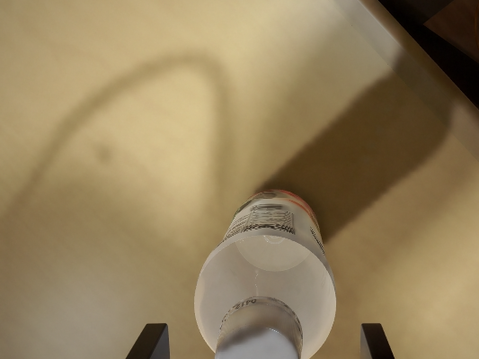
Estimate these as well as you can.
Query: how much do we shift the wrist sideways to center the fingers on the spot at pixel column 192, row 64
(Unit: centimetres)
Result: For the spot at pixel column 192, row 64: 6.3 centimetres left.
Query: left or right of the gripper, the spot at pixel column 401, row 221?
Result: Right, no doubt.
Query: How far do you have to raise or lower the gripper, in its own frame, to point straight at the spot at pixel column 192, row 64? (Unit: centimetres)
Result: The gripper should go 11.1 centimetres up.
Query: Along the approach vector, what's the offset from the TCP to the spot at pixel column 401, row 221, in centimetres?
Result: About 19.2 centimetres along the axis.
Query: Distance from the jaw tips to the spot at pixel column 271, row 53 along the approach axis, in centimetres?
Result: 20.1 centimetres forward.
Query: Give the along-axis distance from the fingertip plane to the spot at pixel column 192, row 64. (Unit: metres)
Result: About 0.201 metres.
